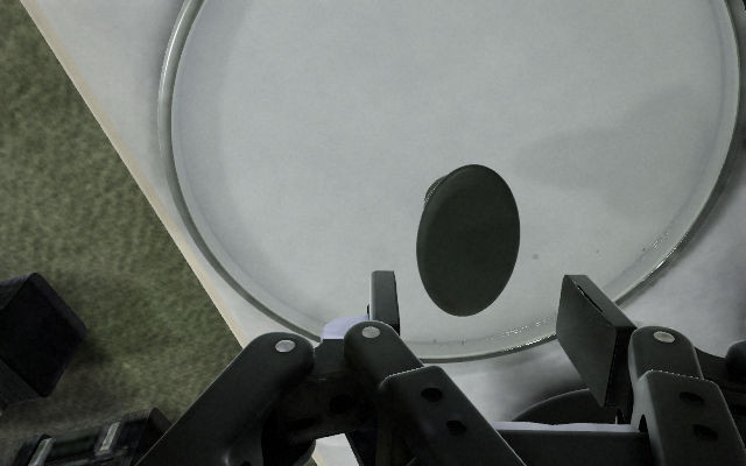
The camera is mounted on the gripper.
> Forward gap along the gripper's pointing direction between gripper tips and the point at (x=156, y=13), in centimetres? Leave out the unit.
6.1
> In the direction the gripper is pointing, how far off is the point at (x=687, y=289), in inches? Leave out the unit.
3.9
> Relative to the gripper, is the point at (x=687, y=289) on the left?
no
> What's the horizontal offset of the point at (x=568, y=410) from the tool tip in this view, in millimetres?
right 78
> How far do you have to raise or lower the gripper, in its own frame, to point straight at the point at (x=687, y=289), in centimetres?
down 4.5
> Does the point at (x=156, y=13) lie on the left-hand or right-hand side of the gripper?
left
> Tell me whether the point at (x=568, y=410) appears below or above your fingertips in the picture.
below
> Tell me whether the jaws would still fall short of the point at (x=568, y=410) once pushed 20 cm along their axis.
no
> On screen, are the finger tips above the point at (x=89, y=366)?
yes
